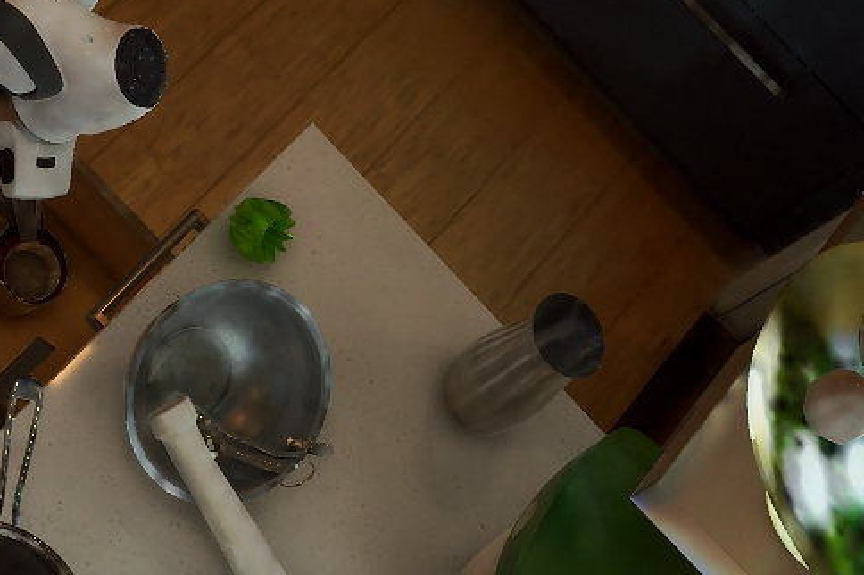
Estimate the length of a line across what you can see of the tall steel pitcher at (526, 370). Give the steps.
True size ≈ 8.2 cm
Edges: (498, 327), (548, 403)
Size in pixels = √((548 − 498)² + (403 − 327)²) = 91 px
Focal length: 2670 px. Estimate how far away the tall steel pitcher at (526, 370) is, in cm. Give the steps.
Distance = focal length × true size ÷ size in pixels = 2670 × 8.2 ÷ 91 = 240.6 cm
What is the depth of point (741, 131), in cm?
376.8
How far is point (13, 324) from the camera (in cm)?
267.2
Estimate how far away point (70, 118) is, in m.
2.290
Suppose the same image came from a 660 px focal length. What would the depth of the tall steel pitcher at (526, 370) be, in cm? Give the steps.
Distance = focal length × true size ÷ size in pixels = 660 × 8.2 ÷ 91 = 59.5 cm
